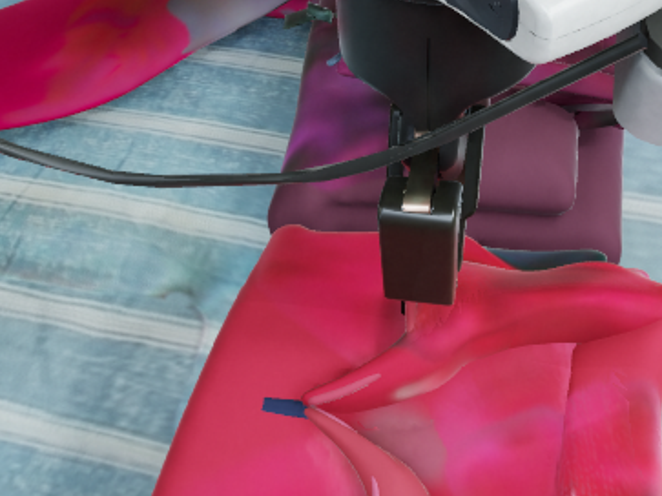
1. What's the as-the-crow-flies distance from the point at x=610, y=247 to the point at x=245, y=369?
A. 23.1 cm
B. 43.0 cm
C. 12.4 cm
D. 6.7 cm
A. 23.1 cm
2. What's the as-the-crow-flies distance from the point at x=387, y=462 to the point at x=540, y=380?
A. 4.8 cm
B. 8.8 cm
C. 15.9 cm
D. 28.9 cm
B. 8.8 cm
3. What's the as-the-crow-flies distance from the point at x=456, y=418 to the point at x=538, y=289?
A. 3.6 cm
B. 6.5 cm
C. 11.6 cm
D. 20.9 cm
B. 6.5 cm
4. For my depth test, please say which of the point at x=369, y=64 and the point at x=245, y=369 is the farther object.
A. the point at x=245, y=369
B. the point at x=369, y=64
A. the point at x=245, y=369
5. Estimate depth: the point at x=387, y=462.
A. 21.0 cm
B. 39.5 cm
B. 39.5 cm
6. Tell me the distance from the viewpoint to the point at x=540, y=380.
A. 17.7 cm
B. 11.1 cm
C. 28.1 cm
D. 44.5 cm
D. 44.5 cm
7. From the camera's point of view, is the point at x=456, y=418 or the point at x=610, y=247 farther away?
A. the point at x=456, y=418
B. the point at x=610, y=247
B. the point at x=610, y=247
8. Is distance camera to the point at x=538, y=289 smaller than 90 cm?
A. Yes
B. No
A. Yes
